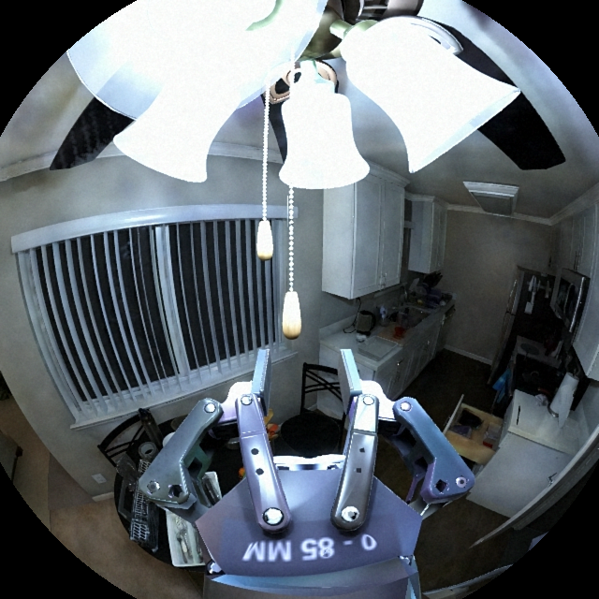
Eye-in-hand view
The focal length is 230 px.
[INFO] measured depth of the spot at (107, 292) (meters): 1.042
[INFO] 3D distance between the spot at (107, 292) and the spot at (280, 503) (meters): 1.487
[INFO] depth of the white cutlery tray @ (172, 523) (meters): 0.601
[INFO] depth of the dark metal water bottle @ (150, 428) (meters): 0.991
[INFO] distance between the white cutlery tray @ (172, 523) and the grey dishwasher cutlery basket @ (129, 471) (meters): 0.315
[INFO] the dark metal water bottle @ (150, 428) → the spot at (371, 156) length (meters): 2.203
